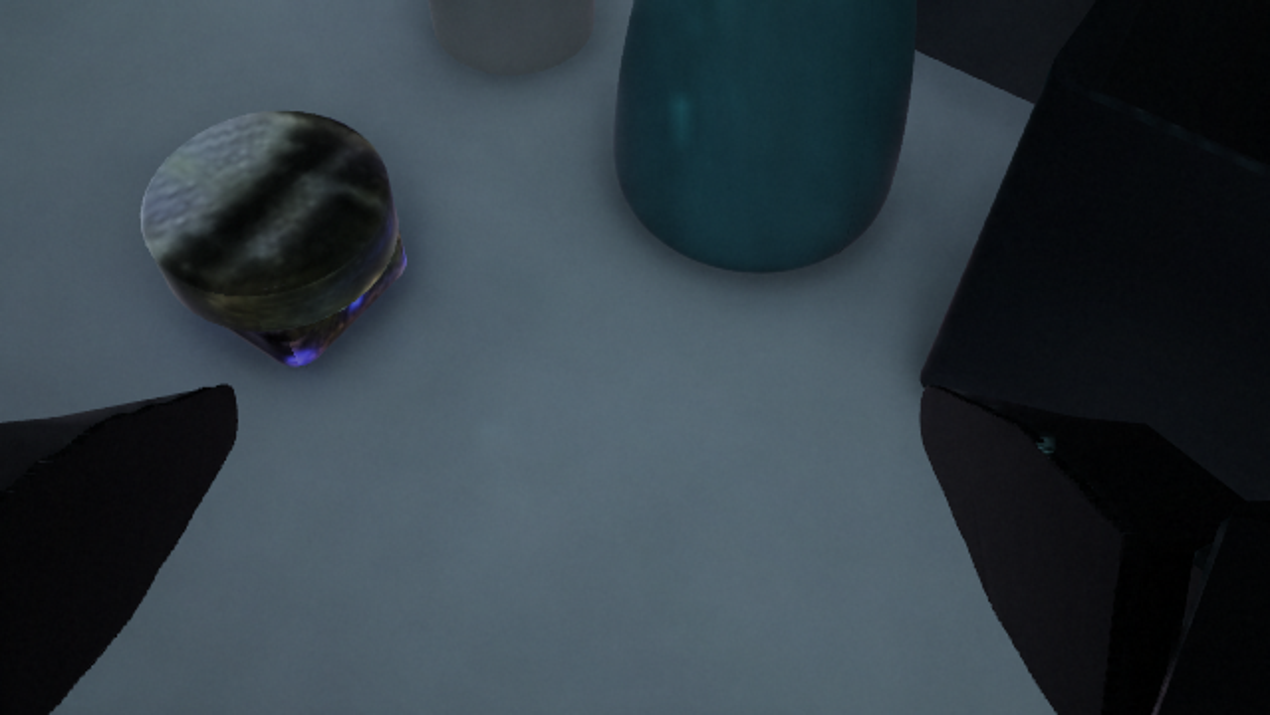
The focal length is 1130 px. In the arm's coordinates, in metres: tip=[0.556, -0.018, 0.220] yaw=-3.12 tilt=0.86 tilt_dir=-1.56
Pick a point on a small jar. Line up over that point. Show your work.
Small jar: at (288, 197)
Spot straight below the gripper: (593, 689)
Gap right in the image ≈ -0.079 m
Gap up in the image ≈ 0.113 m
Image right, in the arm's axes = (cos(yaw), sin(yaw)) = (cos(-3.12), sin(-3.12)) = (-1.000, -0.022)
Image up, in the arm's axes = (-sin(yaw), cos(yaw)) = (0.022, -1.000)
Move = gap right · image right + gap up · image up = -0.079 · (-1.000, -0.022) + 0.113 · (0.022, -1.000) = (0.081, -0.111) m
Target = tip + move = (0.556, -0.018) + (0.081, -0.111) = (0.637, -0.129) m
Distance to move = √(0.081² + (-0.111)²) = 0.137 m
Lined up already (within 0.02 m)? 0.137 ≥ 0.02, so no
